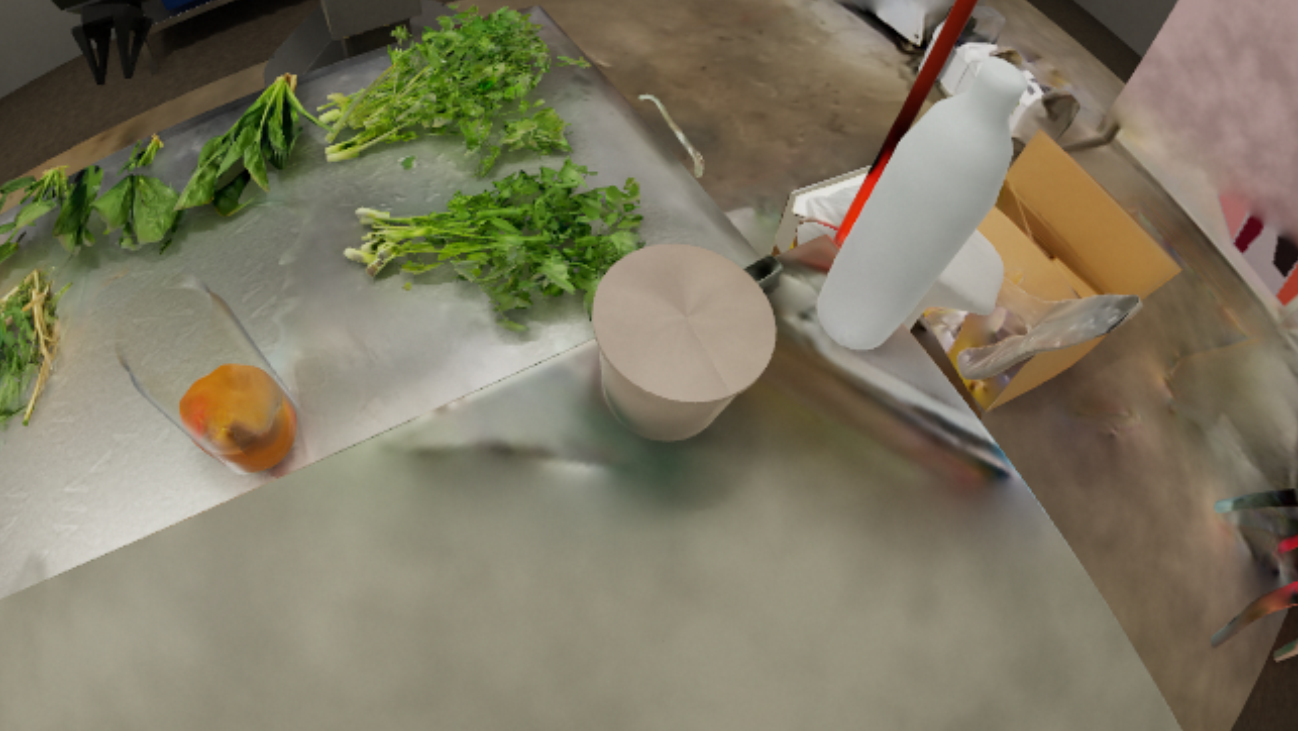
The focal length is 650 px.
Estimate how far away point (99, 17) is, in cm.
51.1
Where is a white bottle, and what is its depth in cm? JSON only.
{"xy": [969, 132], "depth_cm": 31.8}
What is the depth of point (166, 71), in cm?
177.2
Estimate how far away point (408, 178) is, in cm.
68.8
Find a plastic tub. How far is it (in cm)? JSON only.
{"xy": [711, 332], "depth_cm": 37.5}
